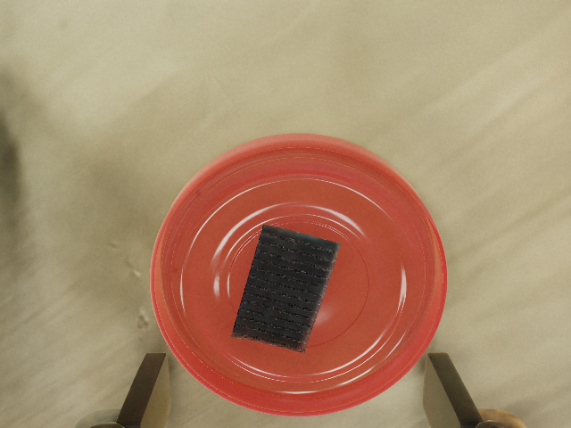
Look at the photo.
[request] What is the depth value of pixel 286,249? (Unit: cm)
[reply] Roughly 16.0 cm
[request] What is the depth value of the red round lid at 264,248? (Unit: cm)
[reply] Roughly 16.1 cm
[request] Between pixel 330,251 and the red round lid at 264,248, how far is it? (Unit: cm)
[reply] Roughly 2.0 cm
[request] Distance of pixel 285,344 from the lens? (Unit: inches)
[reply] Roughly 6.7 in
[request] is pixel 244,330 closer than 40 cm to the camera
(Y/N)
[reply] Y
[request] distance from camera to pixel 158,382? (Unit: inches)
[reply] Roughly 6.5 in
